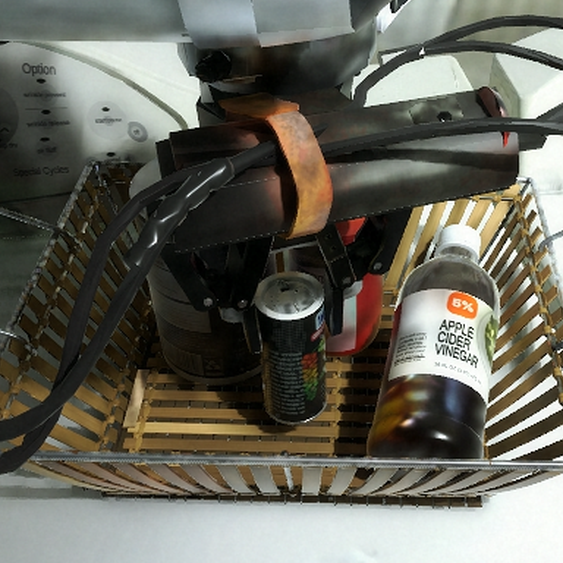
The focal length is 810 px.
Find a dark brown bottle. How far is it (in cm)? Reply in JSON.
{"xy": [440, 329], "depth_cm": 50.0}
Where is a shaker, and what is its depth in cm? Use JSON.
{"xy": [301, 305], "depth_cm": 45.5}
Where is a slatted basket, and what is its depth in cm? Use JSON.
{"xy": [349, 469], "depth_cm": 41.7}
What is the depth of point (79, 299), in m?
0.249
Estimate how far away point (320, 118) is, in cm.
30.3
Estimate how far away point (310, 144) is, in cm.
28.4
